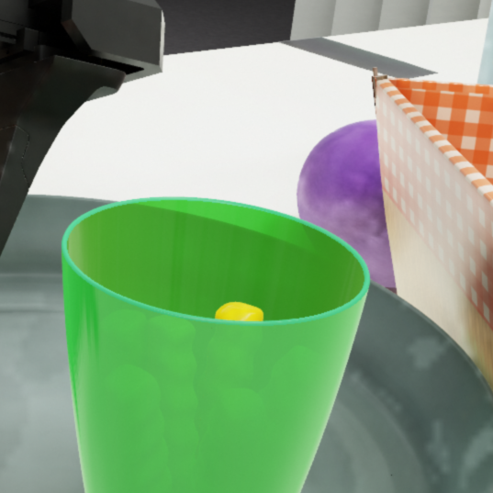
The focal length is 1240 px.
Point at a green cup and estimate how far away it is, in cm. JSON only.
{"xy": [227, 406], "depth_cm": 28.5}
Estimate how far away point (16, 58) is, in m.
0.390
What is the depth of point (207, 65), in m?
0.853
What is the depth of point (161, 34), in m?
0.386
